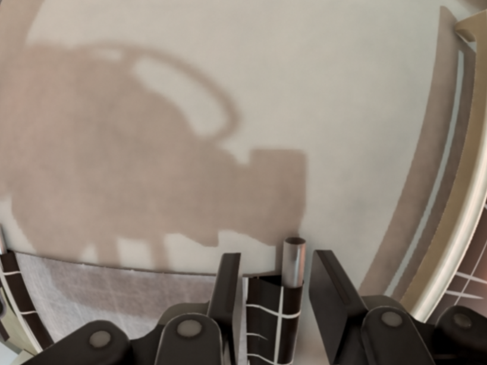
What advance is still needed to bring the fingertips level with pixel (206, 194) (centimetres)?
3.3 centimetres.

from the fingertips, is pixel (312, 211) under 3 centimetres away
Nope.

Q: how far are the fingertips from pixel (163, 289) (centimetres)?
7.5 centimetres.

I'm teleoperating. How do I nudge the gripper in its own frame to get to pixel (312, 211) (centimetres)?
Right: 2.0 centimetres; up: 1.5 centimetres; forward: 3.3 centimetres.

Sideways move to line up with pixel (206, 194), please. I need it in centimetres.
Left: 3.2 centimetres.

